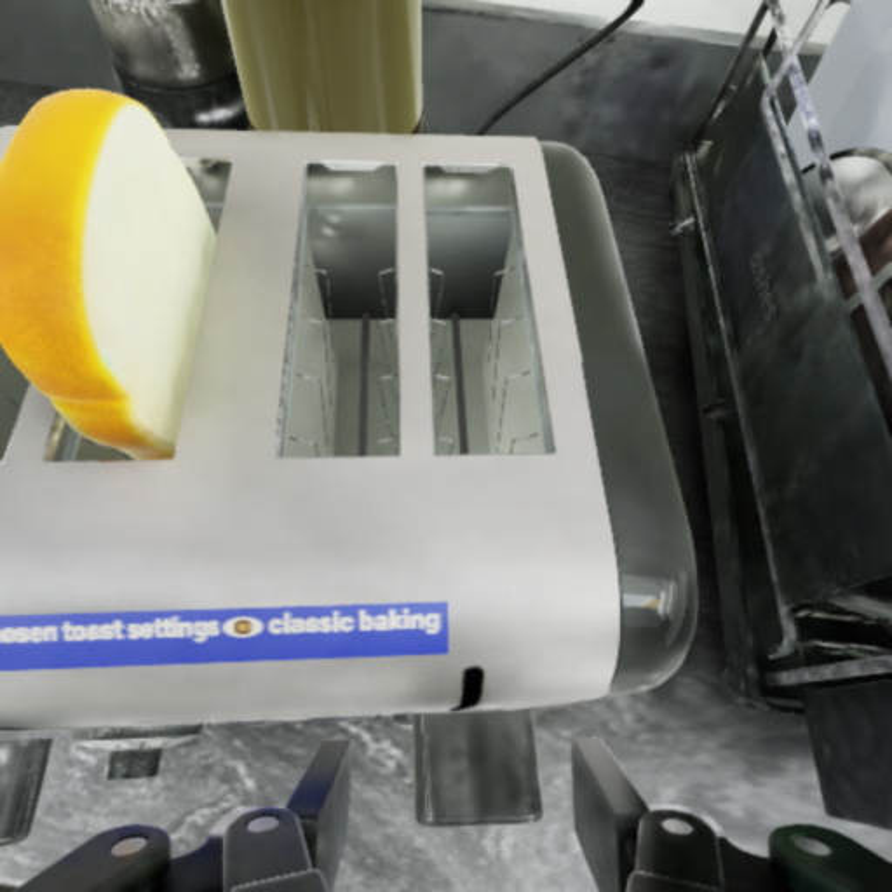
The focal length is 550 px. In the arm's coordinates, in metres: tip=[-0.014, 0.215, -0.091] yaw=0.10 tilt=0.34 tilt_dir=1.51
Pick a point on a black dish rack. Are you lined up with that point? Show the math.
Black dish rack: at (765, 290)
Where the gripper would land: (460, 777)
Offset right in the picture ≈ 0.177 m
Offset up in the picture ≈ 0.228 m
Picture right, in the arm's axes = (cos(yaw), sin(yaw)) = (cos(0.10), sin(0.10)) = (0.995, 0.100)
Picture up, in the arm's axes = (-sin(yaw), cos(yaw)) = (-0.100, 0.995)
Move = offset right × picture right + offset up × picture up = 0.177 × (0.995, 0.100) + 0.228 × (-0.100, 0.995) = (0.153, 0.245) m
Goal = tip + move = (-0.014, 0.215) + (0.153, 0.245) = (0.139, 0.460) m
Distance to move = √(0.153² + 0.245²) = 0.289 m
Lined up (within 0.02 m)? 0.289 ≥ 0.02, so no
